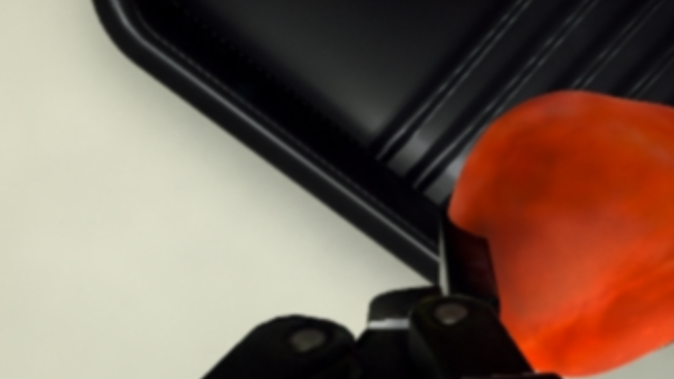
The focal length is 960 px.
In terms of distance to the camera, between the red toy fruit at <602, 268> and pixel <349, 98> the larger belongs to pixel <349, 98>.
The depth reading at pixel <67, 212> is 37.0 centimeters.
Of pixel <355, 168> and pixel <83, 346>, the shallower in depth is pixel <355, 168>.
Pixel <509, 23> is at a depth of 32.7 centimeters.
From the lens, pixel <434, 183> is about 35.2 centimeters away.
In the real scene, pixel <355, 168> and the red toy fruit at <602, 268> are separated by 18.9 centimeters, point to point.
